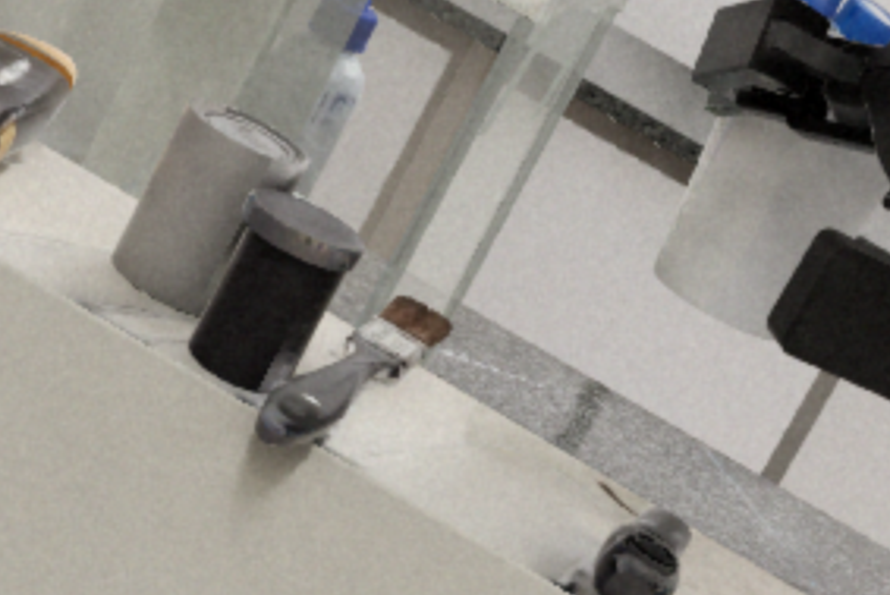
the black canister at (294, 294) span across (centimeters): 3
depth of the black canister at (294, 294) (centimeters): 67
the dark handled paintbrush at (366, 351) z-depth (centimeters): 74
